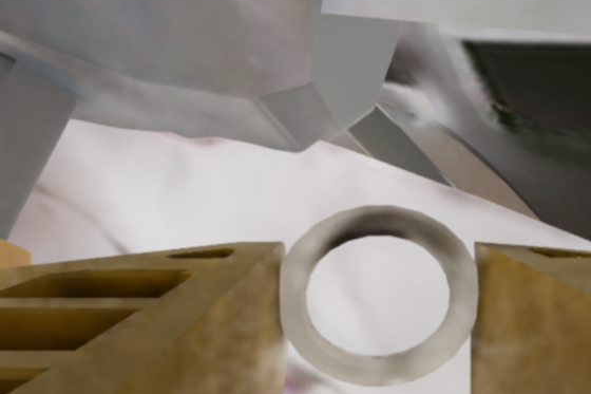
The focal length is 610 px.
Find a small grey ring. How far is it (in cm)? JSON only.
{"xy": [453, 332], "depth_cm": 6.6}
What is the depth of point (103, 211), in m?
0.095
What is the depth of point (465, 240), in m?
0.066
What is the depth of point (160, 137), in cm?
8.5
